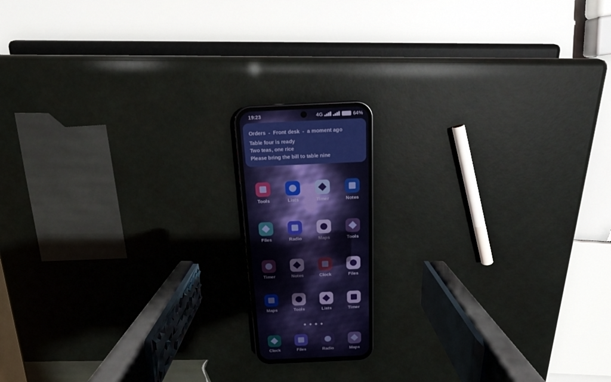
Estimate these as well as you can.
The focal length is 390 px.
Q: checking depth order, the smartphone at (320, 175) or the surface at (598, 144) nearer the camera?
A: The smartphone at (320, 175) is nearer.
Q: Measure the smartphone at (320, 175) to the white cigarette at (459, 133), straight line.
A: Roughly 8.1 centimeters.
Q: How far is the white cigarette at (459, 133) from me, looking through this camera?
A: That's 21.6 centimeters.
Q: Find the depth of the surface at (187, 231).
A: 23.7 centimeters, roughly.
